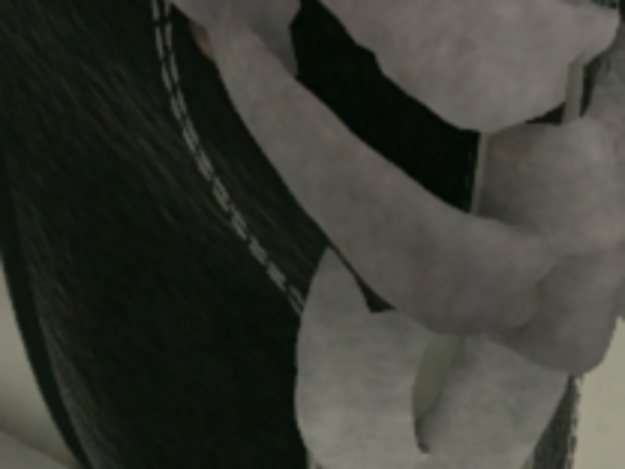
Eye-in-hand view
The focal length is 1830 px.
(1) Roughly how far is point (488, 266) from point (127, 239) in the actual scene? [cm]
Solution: My estimate is 6.3 centimetres.
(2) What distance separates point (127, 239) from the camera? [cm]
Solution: Its depth is about 17.0 centimetres.
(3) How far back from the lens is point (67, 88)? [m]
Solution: The camera is 0.162 metres from point (67, 88).
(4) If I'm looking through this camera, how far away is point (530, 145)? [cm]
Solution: Roughly 11.2 centimetres.
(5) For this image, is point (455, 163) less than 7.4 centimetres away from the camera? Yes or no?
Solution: No
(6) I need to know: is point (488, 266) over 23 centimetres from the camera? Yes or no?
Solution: No
